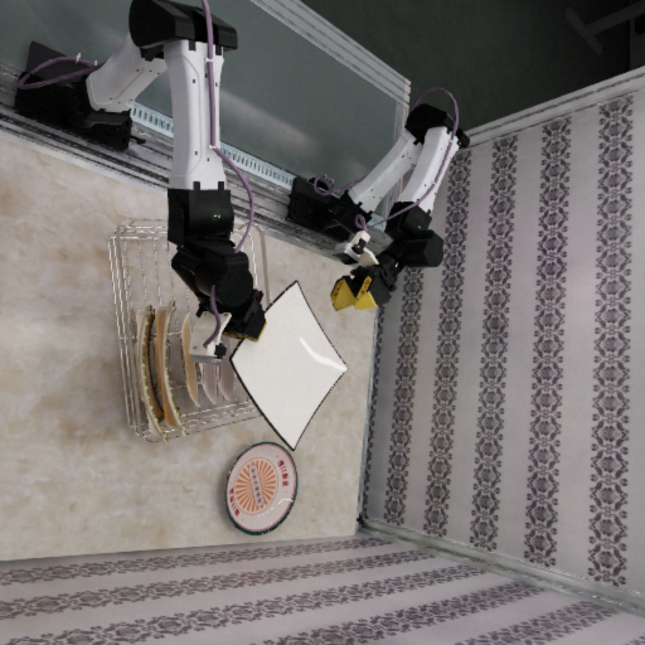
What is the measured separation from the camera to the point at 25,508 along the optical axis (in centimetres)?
95.3

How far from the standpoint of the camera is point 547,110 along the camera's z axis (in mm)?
1321

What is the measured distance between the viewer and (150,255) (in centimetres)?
113.0

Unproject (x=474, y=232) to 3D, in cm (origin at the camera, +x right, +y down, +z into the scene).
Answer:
(39.3, -23.3, 145.3)

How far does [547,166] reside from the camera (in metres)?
1.330

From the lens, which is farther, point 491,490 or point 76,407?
point 491,490

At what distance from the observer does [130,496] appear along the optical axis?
1.074m

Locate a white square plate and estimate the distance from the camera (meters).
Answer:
(301, 377), 1.012 meters

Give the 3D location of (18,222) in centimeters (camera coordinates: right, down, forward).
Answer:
(-52.7, -17.4, 97.1)

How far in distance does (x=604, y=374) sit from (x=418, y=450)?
0.501m

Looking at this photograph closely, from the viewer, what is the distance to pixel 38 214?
3.261 feet

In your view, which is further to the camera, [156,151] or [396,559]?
[396,559]

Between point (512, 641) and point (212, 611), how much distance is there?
17.48 inches

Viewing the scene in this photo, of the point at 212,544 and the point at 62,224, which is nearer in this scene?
the point at 62,224

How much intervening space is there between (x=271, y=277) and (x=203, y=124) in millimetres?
629

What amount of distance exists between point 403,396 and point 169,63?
1.054 meters

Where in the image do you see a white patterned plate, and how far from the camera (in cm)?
[253,493], 124.5 cm

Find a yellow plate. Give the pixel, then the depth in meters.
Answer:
[144, 333], 0.881 meters

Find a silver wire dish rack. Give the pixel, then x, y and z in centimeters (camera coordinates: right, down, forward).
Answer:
(137, 405), at (-32.2, 14.4, 97.8)

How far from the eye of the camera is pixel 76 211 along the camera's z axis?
1.038 metres

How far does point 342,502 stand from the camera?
4.718 feet
